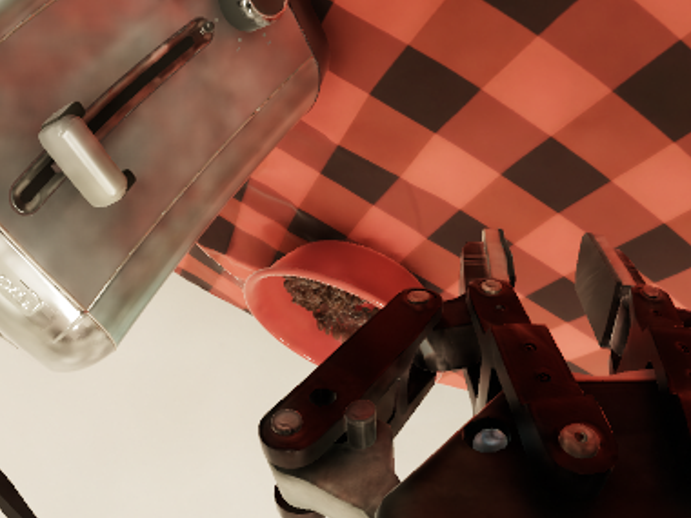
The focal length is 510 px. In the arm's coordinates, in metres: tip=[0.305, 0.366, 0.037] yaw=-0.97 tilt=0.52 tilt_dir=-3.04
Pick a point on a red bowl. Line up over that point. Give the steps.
Red bowl: at (379, 277)
Spot straight below the gripper: (568, 109)
Offset right in the image ~ -0.088 m
Offset up in the image ~ -0.131 m
Image right, in the arm's axes = (cos(yaw), sin(yaw)) = (cos(-0.97), sin(-0.97)) = (0.565, -0.825)
Image up, in the arm's axes = (-sin(yaw), cos(yaw)) = (0.825, 0.565)
Move = offset right * image right + offset up * image up = -0.088 * (0.565, -0.825) + (-0.131) * (0.825, 0.565) = (-0.158, -0.001) m
Target = tip + move = (0.305, 0.366) + (-0.158, -0.001) = (0.147, 0.365) m
Distance to move = sqrt((-0.158)**2 + (-0.001)**2) = 0.158 m
Lined up before moving (within 0.02 m)? 0.158 >= 0.02, so no
